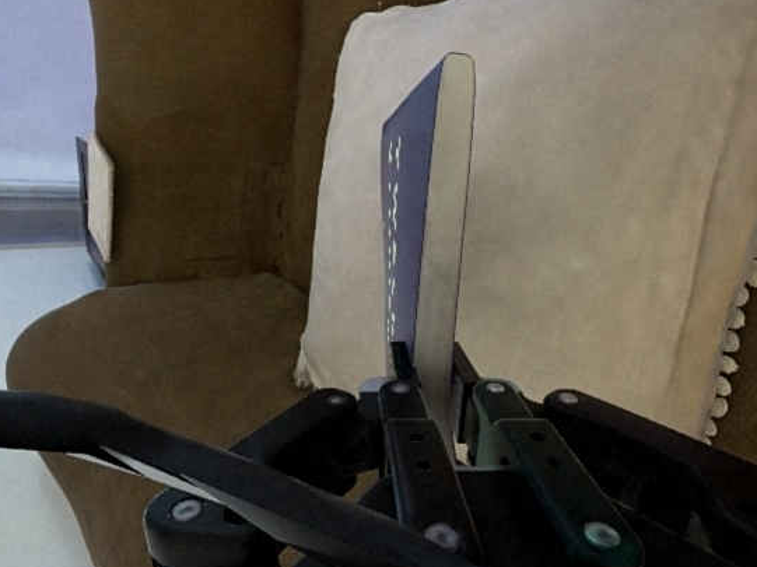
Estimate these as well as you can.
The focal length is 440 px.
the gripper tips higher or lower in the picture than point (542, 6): lower
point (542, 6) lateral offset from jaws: 11.2cm right
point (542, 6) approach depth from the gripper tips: 21.6cm
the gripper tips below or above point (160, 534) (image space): above
